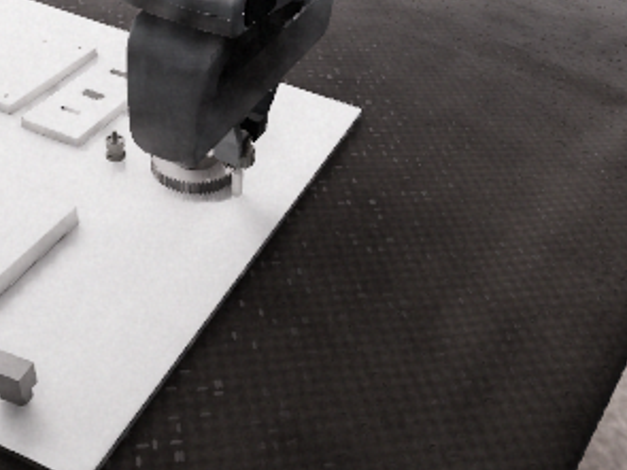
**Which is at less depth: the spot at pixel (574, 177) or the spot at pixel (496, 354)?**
The spot at pixel (496, 354) is the nearer one.

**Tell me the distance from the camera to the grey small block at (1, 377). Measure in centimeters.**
Around 37.6 cm.

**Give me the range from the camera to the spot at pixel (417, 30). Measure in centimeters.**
About 77.7 cm from the camera.

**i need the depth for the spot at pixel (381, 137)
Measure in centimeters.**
Approximately 62.4 cm.

